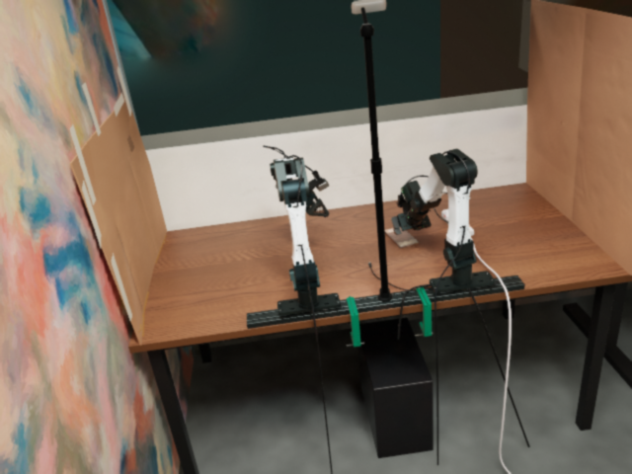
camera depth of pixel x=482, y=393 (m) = 2.49
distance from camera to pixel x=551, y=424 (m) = 2.31
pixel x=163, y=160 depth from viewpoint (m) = 2.39
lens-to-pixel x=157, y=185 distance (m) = 2.43
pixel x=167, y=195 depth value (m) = 2.45
